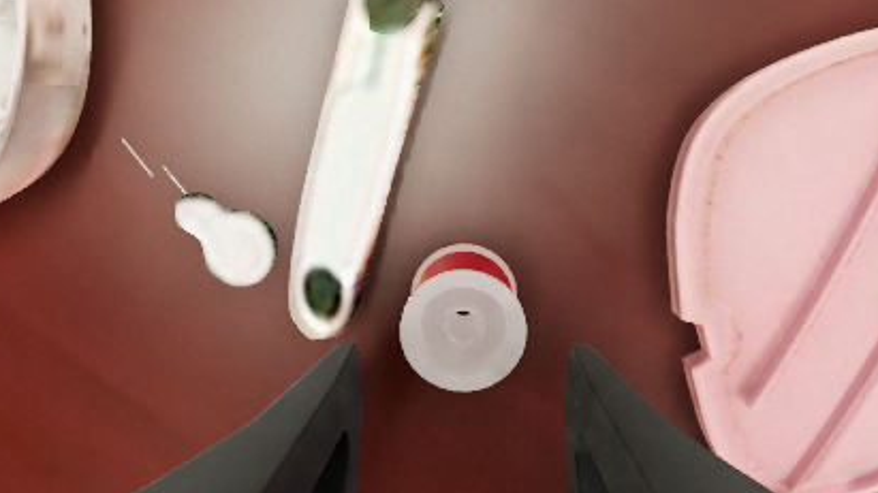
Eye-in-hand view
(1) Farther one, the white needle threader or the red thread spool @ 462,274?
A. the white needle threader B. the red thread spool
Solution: A
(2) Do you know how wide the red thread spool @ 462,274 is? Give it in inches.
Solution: 0.9 in
